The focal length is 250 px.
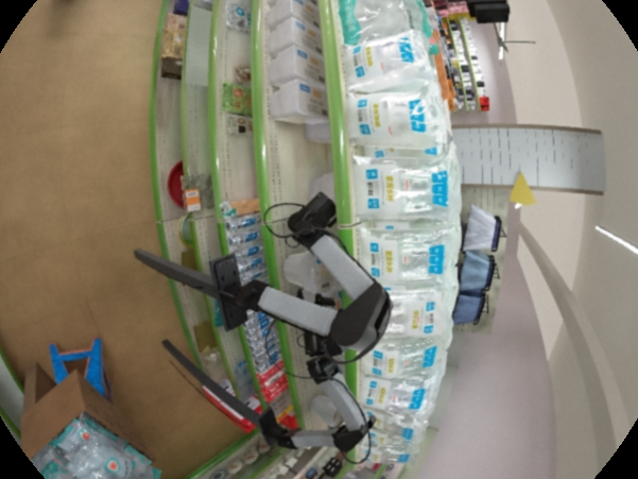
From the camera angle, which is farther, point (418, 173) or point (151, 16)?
point (151, 16)

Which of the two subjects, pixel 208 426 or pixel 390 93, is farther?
pixel 208 426

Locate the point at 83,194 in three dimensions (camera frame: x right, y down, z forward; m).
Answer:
(-1.251, -0.228, 0.914)

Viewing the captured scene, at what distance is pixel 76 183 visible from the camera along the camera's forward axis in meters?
0.87

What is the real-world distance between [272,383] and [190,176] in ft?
3.61

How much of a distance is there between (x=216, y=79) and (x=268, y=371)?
132.5cm

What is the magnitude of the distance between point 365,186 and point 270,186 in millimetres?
317

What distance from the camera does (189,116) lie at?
993 mm

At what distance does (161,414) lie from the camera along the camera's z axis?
1.27 metres

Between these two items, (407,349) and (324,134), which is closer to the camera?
(407,349)

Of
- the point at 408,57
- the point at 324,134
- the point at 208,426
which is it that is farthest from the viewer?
the point at 208,426

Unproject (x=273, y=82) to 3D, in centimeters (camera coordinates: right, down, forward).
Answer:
(-14.5, -49.7, 68.6)

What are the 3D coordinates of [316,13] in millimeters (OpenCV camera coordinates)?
(-8, -824, 663)

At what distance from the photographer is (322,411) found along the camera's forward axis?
3.164ft

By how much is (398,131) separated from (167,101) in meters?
1.34

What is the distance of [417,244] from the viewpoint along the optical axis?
583mm

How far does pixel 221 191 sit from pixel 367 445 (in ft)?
4.03

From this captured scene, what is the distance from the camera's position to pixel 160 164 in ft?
3.83

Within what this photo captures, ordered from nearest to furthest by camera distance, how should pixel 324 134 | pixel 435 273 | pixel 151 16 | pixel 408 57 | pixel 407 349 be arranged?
pixel 408 57, pixel 435 273, pixel 407 349, pixel 324 134, pixel 151 16

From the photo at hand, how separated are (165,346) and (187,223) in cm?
81.7

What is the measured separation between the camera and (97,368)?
0.76 m

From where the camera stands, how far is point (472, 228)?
6.596 ft

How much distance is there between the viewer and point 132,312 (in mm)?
1183
